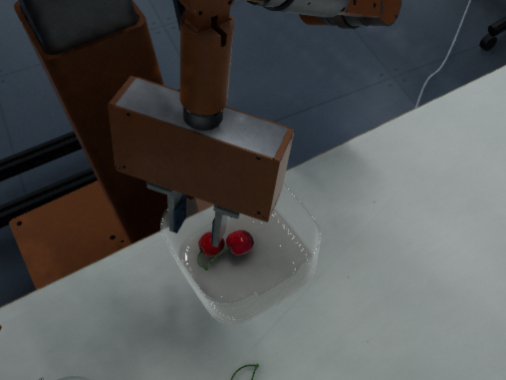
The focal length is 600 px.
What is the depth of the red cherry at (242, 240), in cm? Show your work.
True span ≈ 3.0 cm
Edge pixels: (229, 247), (251, 236)
Span in the image = sqrt((251 - 229)^2 + (247 - 236)^2) = 25 px
Depth = focal length * true span / span in the image = 600 * 3.0 / 25 = 72.0 cm
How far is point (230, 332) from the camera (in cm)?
67.7
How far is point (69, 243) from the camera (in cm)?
134.0
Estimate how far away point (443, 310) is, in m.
0.691
